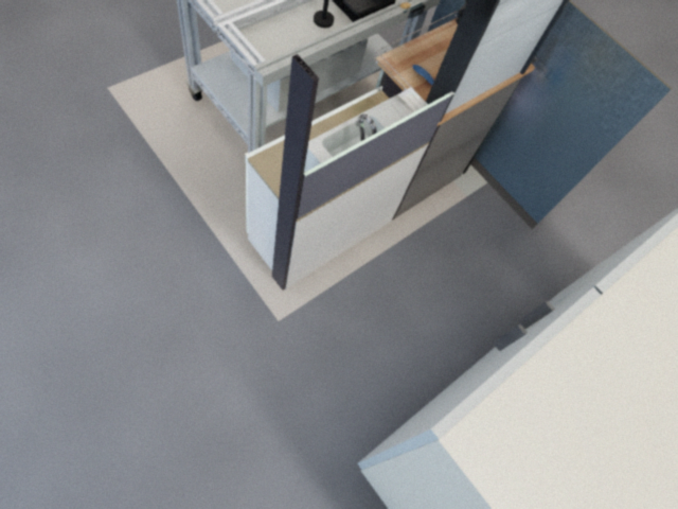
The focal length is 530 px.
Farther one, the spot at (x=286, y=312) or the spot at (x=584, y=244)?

the spot at (x=584, y=244)

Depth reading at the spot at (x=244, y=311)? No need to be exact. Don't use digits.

one hundred sixty-one centimetres

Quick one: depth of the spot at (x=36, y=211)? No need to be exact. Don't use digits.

one hundred sixty-five centimetres

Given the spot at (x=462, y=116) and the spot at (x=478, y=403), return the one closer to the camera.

the spot at (x=478, y=403)

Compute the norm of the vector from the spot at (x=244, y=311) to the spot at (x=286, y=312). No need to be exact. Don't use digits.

thirteen centimetres

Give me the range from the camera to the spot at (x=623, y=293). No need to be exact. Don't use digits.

one hundred one centimetres

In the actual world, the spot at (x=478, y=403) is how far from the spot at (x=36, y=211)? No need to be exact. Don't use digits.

one hundred forty-five centimetres

